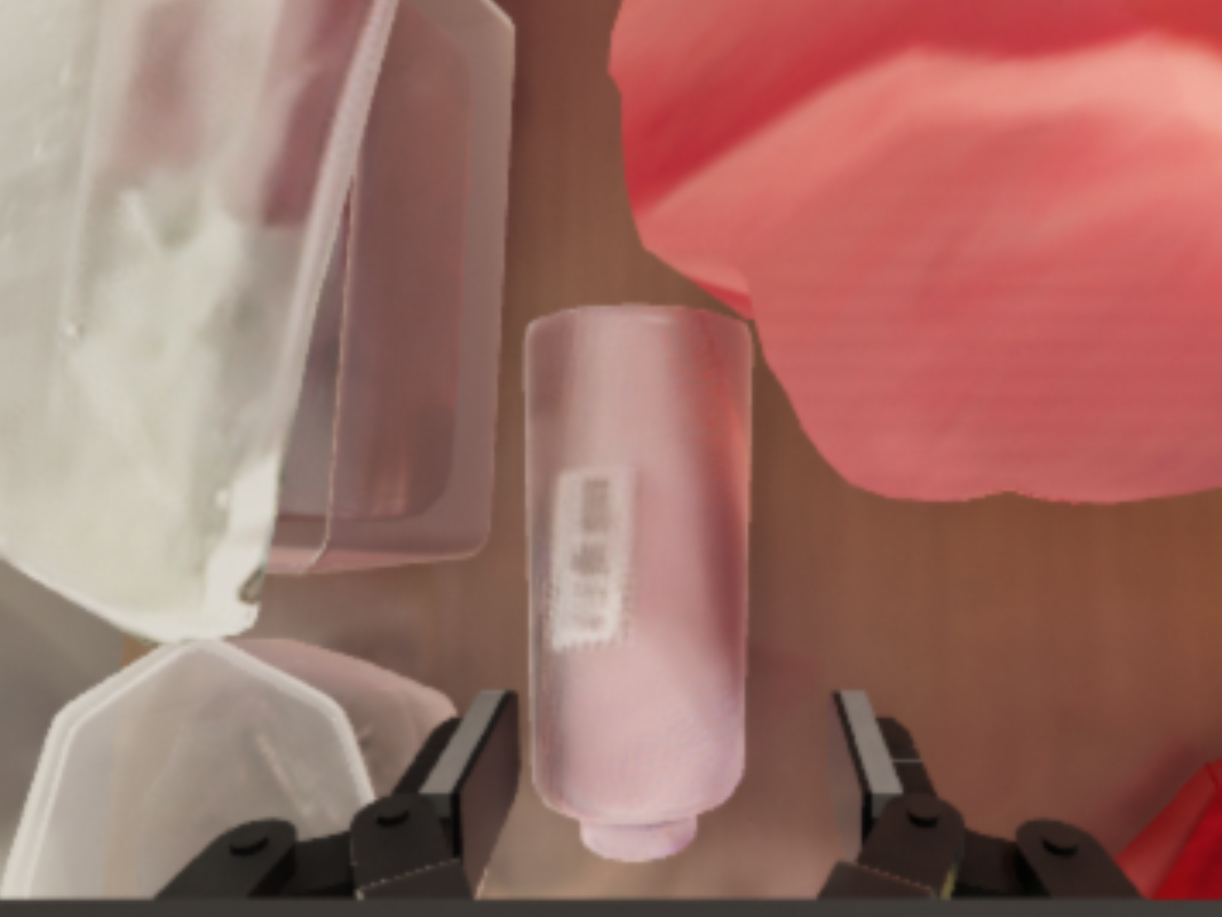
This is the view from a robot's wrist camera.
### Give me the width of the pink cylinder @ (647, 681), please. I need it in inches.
1.9 inches.

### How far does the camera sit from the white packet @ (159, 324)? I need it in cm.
16.6 centimeters.

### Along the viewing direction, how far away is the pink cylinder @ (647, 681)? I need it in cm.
17.2 centimeters.

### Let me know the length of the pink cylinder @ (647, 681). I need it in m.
0.119 meters.

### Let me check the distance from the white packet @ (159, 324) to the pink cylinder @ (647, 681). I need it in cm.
12.1 centimeters.

